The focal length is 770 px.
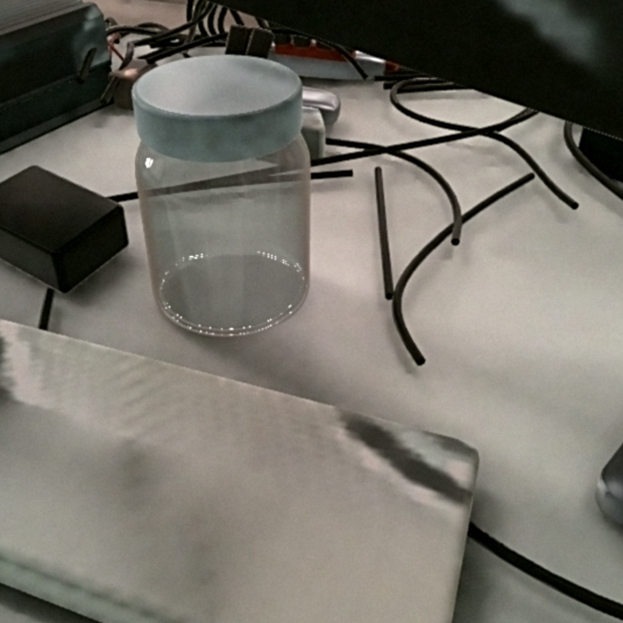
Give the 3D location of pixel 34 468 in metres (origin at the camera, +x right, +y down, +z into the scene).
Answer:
(-0.084, 0.048, 0.232)

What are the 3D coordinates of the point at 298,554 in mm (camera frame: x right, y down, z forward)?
(-4, 66, 209)

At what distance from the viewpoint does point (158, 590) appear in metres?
0.20

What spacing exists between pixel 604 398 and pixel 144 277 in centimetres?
19.9

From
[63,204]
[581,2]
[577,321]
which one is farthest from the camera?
[63,204]

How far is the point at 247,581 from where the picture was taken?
0.665ft

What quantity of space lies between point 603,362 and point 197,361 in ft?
0.52

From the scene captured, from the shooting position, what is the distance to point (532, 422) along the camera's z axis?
27.5 centimetres

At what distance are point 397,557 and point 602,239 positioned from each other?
0.736ft

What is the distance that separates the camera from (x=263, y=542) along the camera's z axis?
21.3 centimetres

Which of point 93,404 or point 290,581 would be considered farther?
point 93,404

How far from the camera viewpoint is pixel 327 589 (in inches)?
7.92

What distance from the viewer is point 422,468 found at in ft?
0.77

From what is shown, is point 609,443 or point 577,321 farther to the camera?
point 577,321

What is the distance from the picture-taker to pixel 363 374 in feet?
0.97

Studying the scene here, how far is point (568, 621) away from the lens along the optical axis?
0.21 metres

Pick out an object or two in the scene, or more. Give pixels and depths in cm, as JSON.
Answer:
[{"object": "small black box", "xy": [48, 227], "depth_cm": 33.5}, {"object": "clear jar", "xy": [204, 253], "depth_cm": 28.2}]
